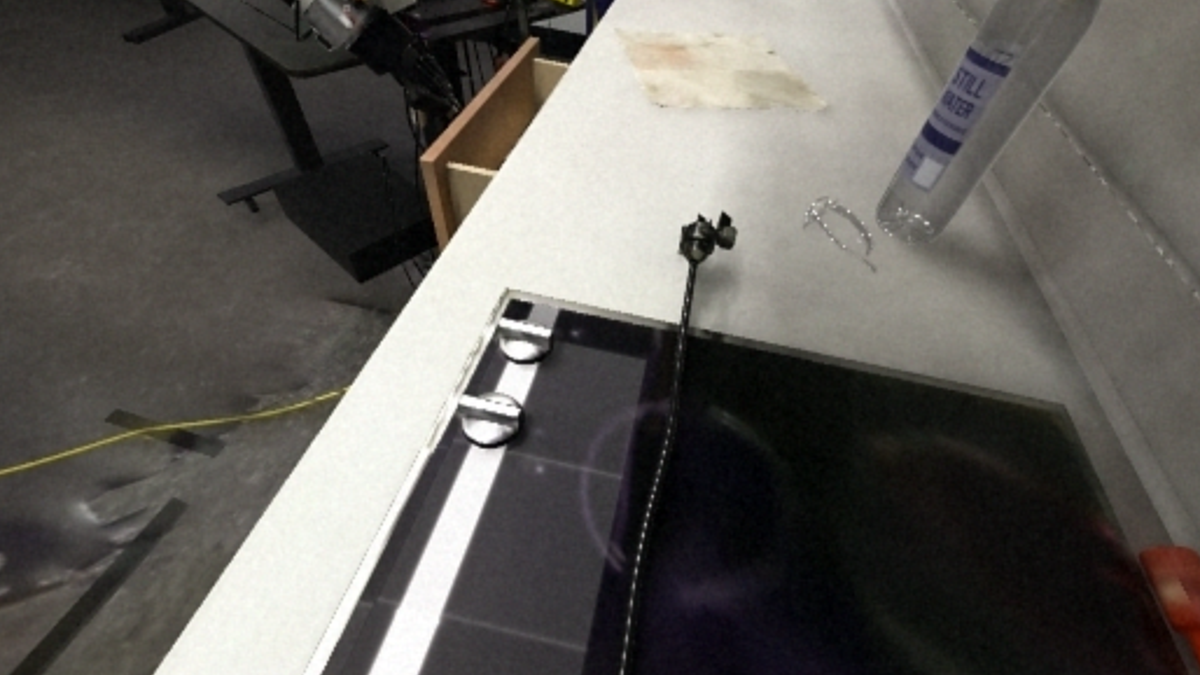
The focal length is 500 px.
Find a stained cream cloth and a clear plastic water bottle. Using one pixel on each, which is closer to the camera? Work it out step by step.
Stained cream cloth: pixel (736, 64), depth ≈ 84.6 cm
Clear plastic water bottle: pixel (1002, 68), depth ≈ 42.1 cm
Comparison: 42.1 < 84.6
Closer to the camera: clear plastic water bottle
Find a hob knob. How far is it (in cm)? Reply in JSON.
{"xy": [538, 337], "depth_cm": 38.6}
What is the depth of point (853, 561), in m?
0.320
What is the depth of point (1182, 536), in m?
0.359
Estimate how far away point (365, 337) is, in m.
1.488
